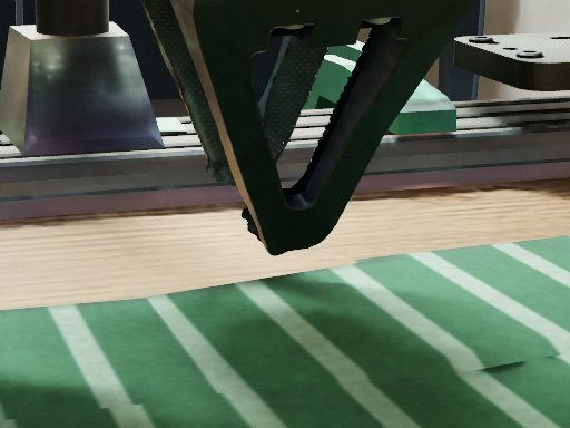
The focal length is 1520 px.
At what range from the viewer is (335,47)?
596mm

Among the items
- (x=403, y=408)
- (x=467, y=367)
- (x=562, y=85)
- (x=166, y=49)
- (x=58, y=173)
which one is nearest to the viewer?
(x=403, y=408)

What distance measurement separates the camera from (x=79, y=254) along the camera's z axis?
44.8 centimetres

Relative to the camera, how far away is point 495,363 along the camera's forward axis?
1.115ft

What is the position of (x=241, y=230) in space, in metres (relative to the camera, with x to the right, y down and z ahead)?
(-0.014, 0.005, 0.476)

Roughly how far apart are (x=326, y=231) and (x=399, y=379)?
0.053 metres

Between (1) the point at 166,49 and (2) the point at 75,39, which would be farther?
(2) the point at 75,39

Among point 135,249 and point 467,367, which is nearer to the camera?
point 467,367

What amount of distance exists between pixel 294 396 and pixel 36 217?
0.188 meters

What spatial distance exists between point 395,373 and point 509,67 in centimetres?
22.8

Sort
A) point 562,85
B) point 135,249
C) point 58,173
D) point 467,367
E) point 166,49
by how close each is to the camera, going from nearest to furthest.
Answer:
1. point 467,367
2. point 166,49
3. point 135,249
4. point 58,173
5. point 562,85

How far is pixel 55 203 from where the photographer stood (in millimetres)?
489

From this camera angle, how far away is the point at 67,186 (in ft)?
1.620

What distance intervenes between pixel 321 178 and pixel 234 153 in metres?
0.026

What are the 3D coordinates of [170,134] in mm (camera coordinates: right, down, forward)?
(-40, -28, 530)

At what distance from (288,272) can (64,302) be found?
0.219ft

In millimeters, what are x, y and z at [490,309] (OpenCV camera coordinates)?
(50, 23, 370)

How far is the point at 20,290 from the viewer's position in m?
0.414

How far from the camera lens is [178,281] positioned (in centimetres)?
42.3

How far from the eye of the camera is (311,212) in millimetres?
366

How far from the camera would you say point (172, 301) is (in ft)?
1.270

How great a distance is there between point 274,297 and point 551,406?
0.300ft

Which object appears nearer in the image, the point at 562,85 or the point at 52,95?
the point at 52,95
